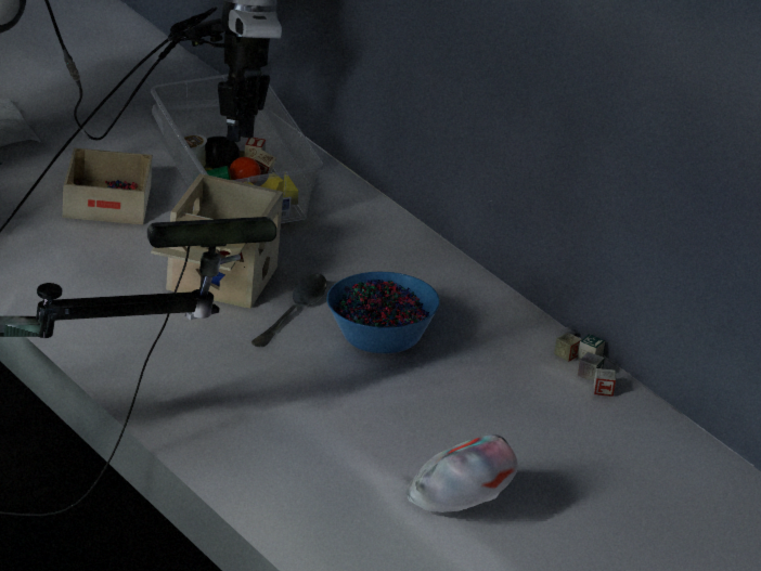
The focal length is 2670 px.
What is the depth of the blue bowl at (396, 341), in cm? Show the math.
Actual size ≈ 16.8 cm
Edges: (331, 313), (435, 313)
Apparent size = 435 - 331 = 104 px
Distance from the camera = focal length · actual size / apparent size = 2670 · 16.8 / 104 = 431.3 cm
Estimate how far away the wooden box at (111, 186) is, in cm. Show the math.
Actual size ≈ 14.2 cm
Edges: (64, 182), (149, 190)
Apparent size = √((149 - 64)² + (190 - 182)²) = 85 px
Distance from the camera = focal length · actual size / apparent size = 2670 · 14.2 / 85 = 446.0 cm
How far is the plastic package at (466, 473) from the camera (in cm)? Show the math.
Actual size ≈ 17.0 cm
Edges: (406, 495), (515, 457)
Apparent size = √((515 - 406)² + (495 - 457)²) = 115 px
Distance from the camera = focal length · actual size / apparent size = 2670 · 17.0 / 115 = 394.7 cm
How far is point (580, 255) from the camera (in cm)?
418.8
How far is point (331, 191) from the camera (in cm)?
455.9
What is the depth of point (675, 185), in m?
3.967
